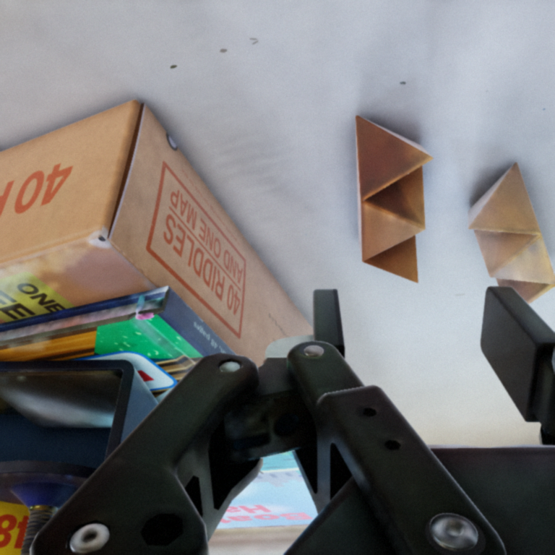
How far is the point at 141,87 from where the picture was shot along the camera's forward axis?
0.16 metres

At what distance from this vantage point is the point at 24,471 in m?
0.16

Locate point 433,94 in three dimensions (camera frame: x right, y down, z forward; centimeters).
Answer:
(4.6, -5.4, 16.3)

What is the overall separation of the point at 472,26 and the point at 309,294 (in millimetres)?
135

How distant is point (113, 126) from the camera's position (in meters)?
0.16

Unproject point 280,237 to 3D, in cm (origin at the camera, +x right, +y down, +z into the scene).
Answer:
(0.1, -1.6, 21.9)

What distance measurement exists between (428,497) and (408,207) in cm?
11.7

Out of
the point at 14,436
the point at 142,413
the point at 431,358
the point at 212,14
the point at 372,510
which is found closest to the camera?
the point at 372,510

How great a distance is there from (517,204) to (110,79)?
13.4 cm

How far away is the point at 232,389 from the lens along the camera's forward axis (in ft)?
0.36

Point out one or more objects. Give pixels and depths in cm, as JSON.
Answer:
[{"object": "small brown block", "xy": [380, 222], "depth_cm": 17.8}]

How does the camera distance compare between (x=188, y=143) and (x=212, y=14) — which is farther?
(x=188, y=143)

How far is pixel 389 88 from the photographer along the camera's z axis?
0.16 m

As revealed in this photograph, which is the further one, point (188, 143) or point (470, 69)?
point (188, 143)

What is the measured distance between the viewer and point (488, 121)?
0.17 m

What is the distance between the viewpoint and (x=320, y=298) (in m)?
0.15

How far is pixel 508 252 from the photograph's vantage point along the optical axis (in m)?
0.19

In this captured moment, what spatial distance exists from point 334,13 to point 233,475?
117 millimetres
